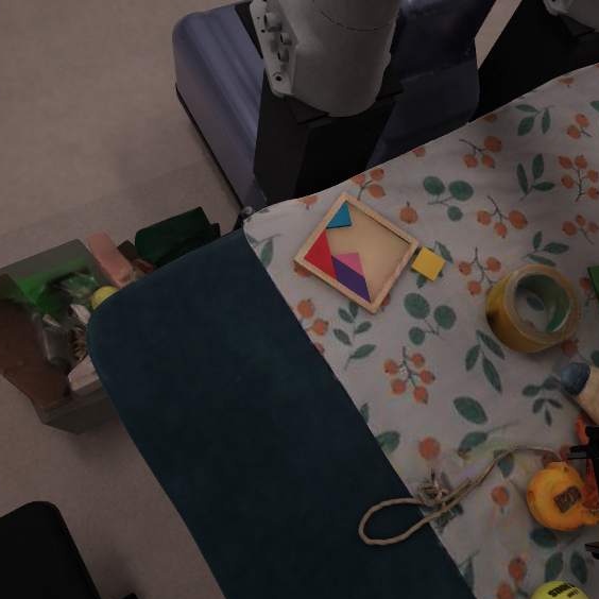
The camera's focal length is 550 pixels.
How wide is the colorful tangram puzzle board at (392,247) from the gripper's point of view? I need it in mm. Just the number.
119
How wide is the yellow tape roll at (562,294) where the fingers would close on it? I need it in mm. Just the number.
114
